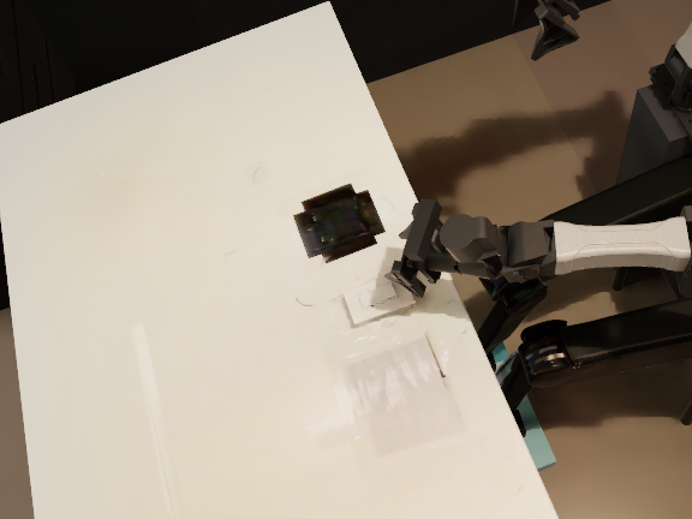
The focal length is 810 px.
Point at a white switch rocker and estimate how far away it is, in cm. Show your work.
Pixel: (367, 299)
Edge pixels: (361, 302), (393, 289)
Span in pixels = √((393 - 361)² + (302 - 289)²) = 35 px
Actual span ≈ 5.9 cm
Distance from the camera = focal length · actual span / span in pixels = 810 · 5.9 / 35 = 136.5 cm
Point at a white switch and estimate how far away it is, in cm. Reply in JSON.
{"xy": [406, 297], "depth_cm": 138.8}
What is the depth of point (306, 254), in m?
1.499
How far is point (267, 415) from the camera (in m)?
1.369
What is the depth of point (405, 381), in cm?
134.9
